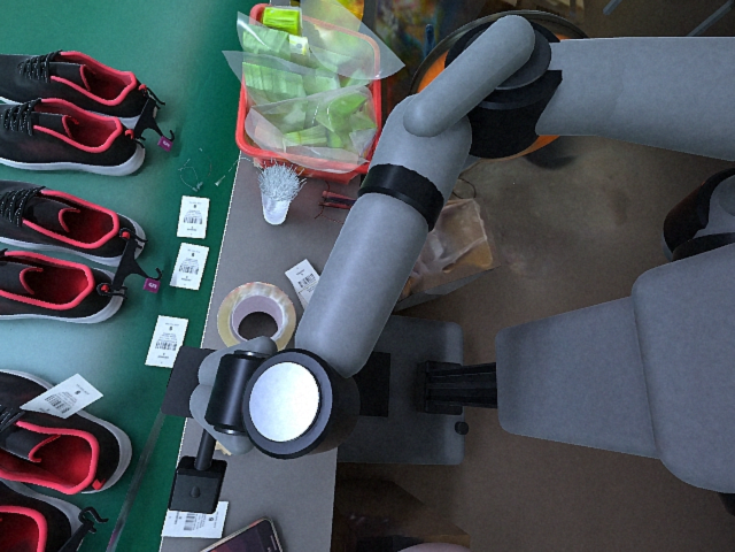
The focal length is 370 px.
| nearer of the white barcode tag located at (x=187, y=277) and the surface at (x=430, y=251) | white barcode tag located at (x=187, y=277) |
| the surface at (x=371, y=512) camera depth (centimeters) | 93.5 |
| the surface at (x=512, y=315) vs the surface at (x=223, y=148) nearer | surface at (x=223, y=148) |
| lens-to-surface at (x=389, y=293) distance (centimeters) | 25.0 |
